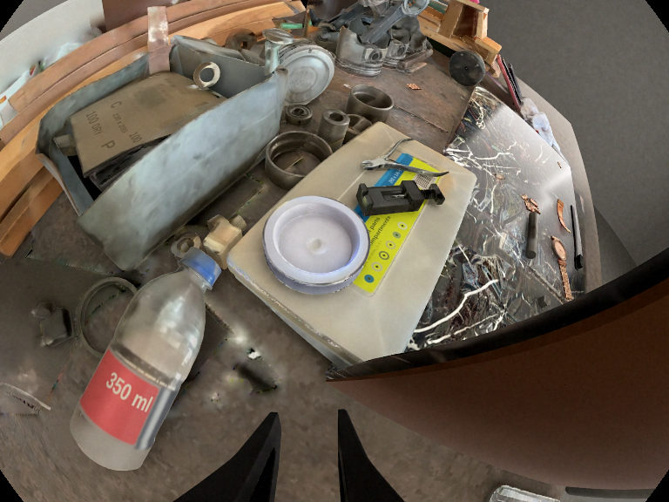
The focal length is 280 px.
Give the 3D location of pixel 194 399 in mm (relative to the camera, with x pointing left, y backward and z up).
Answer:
(111, -178, -118)

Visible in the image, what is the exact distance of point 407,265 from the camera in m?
0.212

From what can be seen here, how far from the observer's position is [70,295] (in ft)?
0.588

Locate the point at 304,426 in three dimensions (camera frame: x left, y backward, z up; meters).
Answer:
(0.024, -0.188, -0.140)

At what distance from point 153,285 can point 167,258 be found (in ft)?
0.225

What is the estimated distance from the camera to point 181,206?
213 mm

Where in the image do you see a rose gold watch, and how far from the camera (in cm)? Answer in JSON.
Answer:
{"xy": [556, 247], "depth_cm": 35.4}

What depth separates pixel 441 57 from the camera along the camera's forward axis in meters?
0.666

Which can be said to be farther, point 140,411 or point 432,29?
point 432,29

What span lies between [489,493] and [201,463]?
279mm

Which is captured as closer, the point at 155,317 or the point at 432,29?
the point at 155,317

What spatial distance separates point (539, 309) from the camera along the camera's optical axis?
0.295 metres

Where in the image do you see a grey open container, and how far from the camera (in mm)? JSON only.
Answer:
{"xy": [212, 141], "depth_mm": 201}

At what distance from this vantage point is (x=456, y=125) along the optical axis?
1.481 feet

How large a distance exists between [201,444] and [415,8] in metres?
0.740

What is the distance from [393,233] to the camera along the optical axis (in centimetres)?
22.7

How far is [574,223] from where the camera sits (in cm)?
41.2

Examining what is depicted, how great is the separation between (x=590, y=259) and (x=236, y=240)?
630 millimetres

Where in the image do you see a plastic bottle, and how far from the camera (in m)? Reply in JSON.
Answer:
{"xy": [112, 430], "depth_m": 0.104}

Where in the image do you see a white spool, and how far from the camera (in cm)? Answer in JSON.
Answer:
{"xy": [336, 252], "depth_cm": 20.2}

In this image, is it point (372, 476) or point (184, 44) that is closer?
point (372, 476)

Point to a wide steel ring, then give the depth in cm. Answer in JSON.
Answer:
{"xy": [287, 144], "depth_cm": 30.5}
